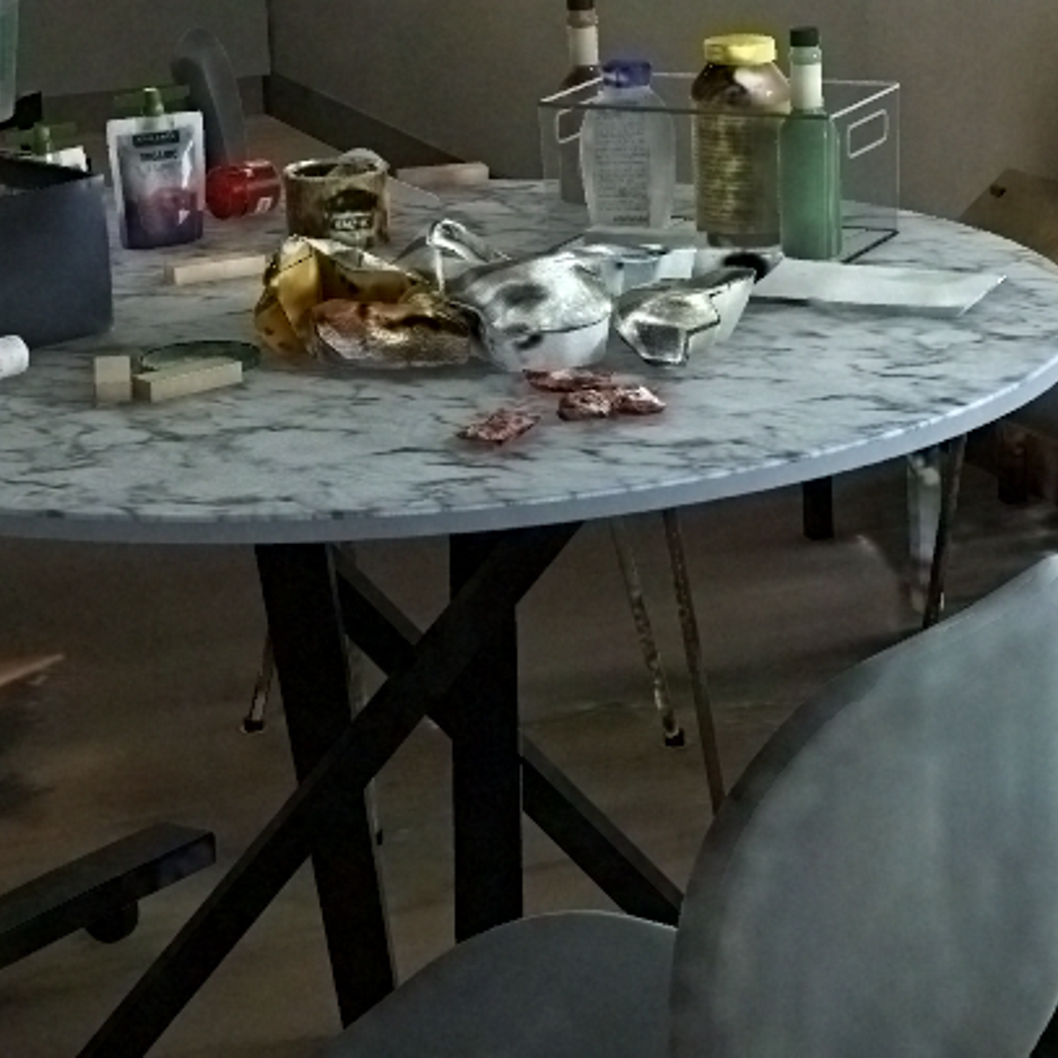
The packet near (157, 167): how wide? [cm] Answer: About 7 centimeters.
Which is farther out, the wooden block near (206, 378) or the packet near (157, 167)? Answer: That's the packet.
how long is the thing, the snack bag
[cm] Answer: 15 centimeters end to end.
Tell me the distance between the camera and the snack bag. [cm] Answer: 278 centimeters from the camera.
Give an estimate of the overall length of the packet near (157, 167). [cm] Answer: Somewhere around 11 centimeters.
